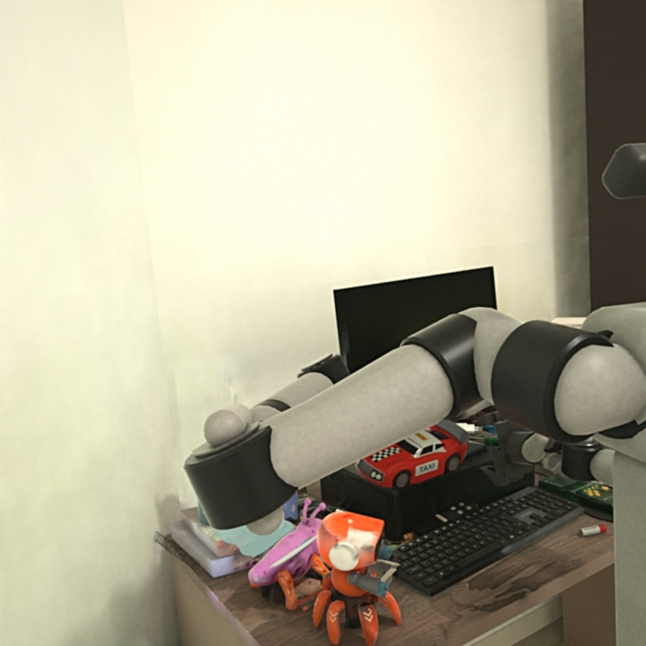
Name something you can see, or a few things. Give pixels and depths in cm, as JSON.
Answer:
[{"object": "pink insect toy", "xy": [282, 555], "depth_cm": 103.4}, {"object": "black keyboard", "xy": [471, 533], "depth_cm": 116.3}, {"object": "orange robot toy", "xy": [355, 542], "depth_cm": 89.3}]

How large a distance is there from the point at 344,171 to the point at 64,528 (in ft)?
3.321

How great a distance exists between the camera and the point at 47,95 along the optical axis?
99.2 centimetres

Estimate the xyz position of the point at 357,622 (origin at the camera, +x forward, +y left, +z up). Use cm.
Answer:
(94.0, -5.1, -44.2)

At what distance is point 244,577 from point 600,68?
1.573 metres

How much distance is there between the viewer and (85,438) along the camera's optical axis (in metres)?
1.042

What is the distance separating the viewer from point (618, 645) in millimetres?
616

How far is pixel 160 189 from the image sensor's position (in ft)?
4.354

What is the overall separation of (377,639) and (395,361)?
543 millimetres

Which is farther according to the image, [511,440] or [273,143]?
[273,143]

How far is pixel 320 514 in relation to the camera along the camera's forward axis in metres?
1.327

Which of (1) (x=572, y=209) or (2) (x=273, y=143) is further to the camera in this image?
(1) (x=572, y=209)

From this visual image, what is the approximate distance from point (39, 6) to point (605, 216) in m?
1.477

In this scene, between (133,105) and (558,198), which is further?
(558,198)

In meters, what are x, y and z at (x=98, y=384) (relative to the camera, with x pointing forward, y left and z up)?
(1.092, 0.385, -0.106)

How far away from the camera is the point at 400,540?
118.5cm

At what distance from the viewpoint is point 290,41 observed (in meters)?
1.463

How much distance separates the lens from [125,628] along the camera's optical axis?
1.135 metres
